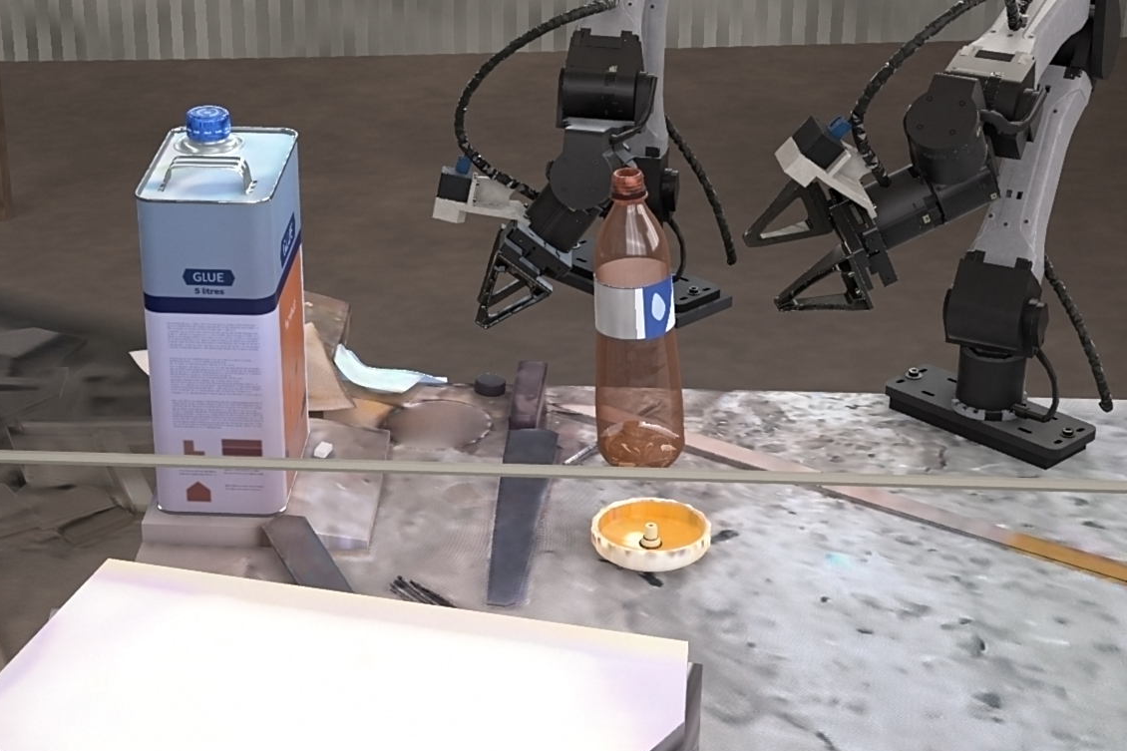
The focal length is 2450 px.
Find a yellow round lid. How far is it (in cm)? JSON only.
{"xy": [681, 539], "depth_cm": 210.2}
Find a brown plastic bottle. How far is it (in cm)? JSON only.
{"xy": [631, 335], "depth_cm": 214.1}
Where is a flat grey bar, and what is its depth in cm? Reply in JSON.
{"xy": [298, 545], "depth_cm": 206.4}
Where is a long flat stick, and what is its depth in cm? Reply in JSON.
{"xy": [897, 503], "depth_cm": 216.0}
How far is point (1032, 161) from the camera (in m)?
2.218
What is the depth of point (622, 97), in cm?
224.5
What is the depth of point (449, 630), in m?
1.597
